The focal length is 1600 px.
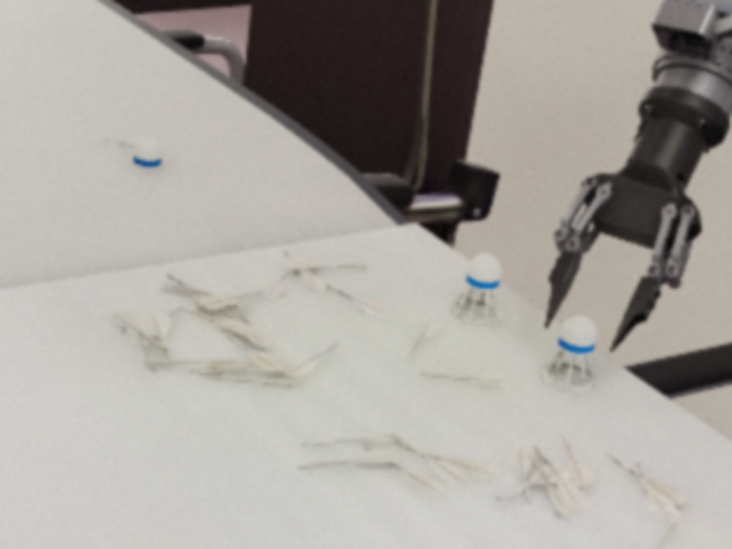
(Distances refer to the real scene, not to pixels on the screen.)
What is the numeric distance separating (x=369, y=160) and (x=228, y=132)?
0.371m

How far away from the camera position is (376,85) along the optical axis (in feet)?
6.316

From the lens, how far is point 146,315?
1.219m

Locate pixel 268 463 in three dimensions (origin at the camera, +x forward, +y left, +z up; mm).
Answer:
(1057, 64, -125)

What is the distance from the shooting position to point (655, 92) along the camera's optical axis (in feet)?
4.101

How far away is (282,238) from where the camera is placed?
1400mm

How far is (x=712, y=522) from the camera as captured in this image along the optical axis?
1.067 m

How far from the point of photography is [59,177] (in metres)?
1.460

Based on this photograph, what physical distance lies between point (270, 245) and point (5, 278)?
240 millimetres

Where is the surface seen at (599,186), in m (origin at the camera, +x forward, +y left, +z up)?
(1.248, -0.175, 0.065)

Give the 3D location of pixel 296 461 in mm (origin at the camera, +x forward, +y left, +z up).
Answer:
(1065, 46, -124)

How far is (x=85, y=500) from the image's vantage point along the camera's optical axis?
3.240 feet

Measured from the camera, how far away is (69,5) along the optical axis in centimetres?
193.5

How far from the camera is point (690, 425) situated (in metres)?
1.182

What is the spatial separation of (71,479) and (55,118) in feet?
2.176
